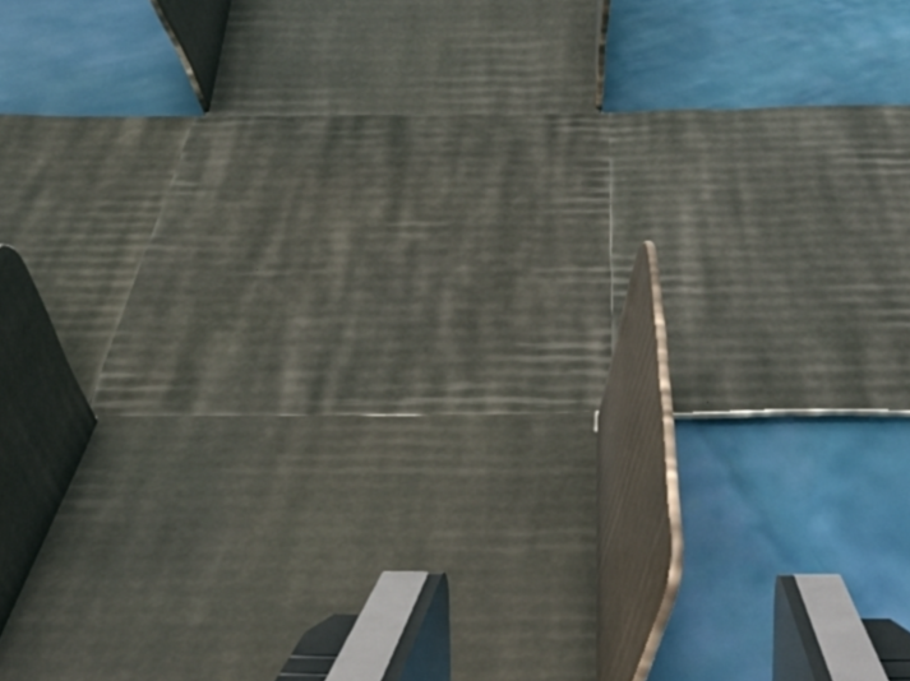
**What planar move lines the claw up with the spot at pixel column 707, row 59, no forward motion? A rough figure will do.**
0.02 m right, 0.07 m up.

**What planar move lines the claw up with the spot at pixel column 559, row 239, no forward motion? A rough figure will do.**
0.01 m left, 0.03 m up.

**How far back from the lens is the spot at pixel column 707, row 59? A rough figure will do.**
0.36 m.

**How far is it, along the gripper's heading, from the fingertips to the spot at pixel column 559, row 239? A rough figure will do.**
0.16 m.

